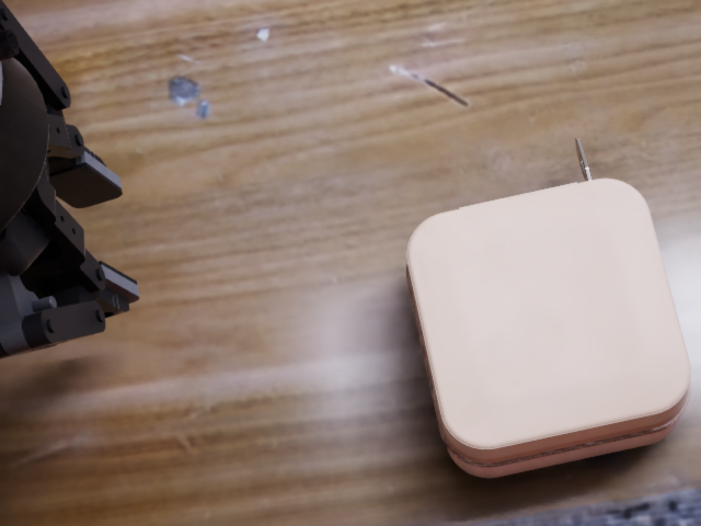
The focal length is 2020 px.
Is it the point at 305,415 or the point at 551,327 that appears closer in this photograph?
the point at 551,327

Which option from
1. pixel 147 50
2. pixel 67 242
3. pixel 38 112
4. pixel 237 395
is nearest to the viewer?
pixel 38 112

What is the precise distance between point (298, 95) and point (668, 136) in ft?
0.520

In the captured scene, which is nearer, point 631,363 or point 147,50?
point 631,363

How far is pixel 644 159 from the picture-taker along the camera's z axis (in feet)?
2.783

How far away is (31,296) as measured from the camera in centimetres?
71.2

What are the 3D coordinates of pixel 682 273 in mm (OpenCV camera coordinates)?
(136, 4, 831)

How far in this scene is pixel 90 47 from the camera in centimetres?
88.8

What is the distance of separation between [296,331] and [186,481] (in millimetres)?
76

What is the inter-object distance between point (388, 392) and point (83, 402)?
126mm

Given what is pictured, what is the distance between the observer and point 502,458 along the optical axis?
2.558 feet

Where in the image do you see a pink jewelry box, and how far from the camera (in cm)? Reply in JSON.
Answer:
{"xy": [578, 334], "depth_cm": 77.2}

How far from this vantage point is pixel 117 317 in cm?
84.7

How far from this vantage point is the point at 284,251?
849mm

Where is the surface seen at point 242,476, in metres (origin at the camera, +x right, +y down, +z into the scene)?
(-0.044, 0.086, 0.820)

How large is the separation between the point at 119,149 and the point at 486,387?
0.677ft

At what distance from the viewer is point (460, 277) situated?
0.783 metres

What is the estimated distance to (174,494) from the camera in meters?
0.820
